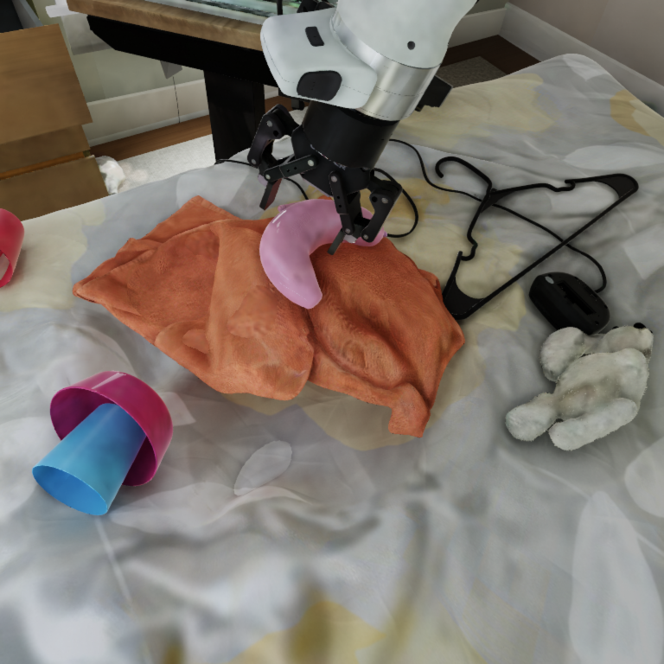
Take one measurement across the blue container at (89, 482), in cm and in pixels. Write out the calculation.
True size ≈ 6.7 cm
Opposite edges: (68, 434), (120, 485)
Apparent size = √((120 - 68)² + (485 - 434)²) = 73 px
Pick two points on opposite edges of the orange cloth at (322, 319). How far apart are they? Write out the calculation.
True size ≈ 44.6 cm
Opposite edges: (97, 266), (456, 351)
Apparent size = √((456 - 97)² + (351 - 266)²) = 369 px
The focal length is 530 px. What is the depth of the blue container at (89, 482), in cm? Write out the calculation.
Distance = focal length · true size / apparent size = 530 · 6.7 / 73 = 48.6 cm
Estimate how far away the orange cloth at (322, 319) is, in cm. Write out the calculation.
Distance = focal length · true size / apparent size = 530 · 44.6 / 369 = 64.1 cm
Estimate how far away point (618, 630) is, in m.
0.46
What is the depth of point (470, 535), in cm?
51.1
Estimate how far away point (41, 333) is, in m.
0.60
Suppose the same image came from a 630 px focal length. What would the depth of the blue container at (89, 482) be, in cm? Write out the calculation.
Distance = focal length · true size / apparent size = 630 · 6.7 / 73 = 57.8 cm
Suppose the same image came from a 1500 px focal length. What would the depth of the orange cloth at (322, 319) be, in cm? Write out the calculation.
Distance = focal length · true size / apparent size = 1500 · 44.6 / 369 = 181.3 cm
